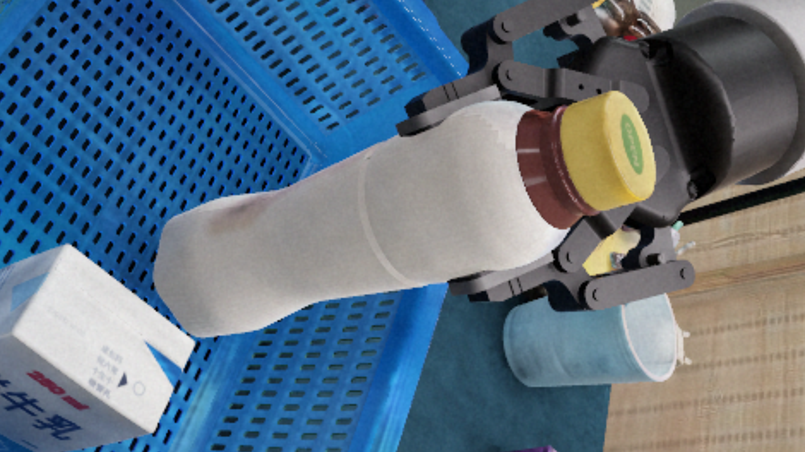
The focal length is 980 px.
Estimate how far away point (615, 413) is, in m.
1.540
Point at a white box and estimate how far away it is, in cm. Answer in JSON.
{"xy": [50, 374], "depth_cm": 32.7}
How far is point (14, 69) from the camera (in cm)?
45.7
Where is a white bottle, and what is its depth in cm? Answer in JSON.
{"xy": [509, 209], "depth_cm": 33.8}
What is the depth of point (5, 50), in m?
0.456
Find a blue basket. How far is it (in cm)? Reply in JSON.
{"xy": [2, 4], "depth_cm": 43.8}
